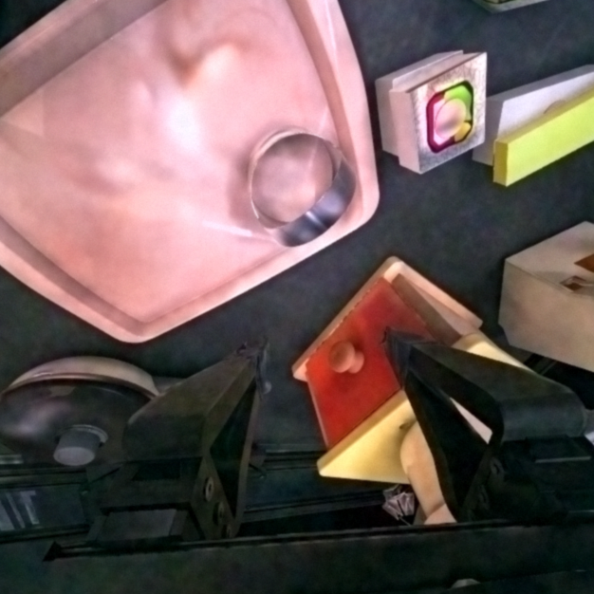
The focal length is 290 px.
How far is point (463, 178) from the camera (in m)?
0.212
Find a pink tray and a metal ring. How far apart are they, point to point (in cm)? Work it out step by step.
Pink tray: pixel (62, 141), depth ≈ 14.8 cm
Metal ring: pixel (344, 185), depth ≈ 13.0 cm
Offset in the image plane ≈ 14.5 cm
Depth offset = 14.8 - 13.0 = 1.8 cm
Straight-line distance = √(offset in the image plane² + depth offset²) = √(14.5² + 1.8²) = 14.6 cm
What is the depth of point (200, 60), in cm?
14.0
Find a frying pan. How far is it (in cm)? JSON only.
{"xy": [125, 371], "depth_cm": 22.2}
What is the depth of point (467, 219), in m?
0.234
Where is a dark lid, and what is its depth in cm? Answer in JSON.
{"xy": [76, 431], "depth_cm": 21.6}
